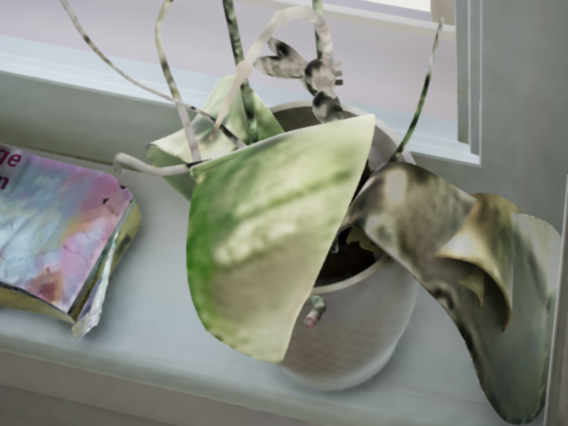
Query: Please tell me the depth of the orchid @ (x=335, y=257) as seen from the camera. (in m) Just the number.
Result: 0.556
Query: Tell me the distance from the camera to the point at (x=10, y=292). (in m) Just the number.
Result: 0.671
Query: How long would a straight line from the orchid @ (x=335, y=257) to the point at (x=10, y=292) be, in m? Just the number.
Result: 0.183
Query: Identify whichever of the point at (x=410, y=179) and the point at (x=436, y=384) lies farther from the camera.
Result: point at (x=436, y=384)
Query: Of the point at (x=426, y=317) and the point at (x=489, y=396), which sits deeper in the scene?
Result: point at (x=426, y=317)
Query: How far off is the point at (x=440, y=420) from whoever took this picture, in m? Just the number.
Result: 0.632
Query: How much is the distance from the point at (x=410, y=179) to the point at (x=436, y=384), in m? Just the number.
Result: 0.126
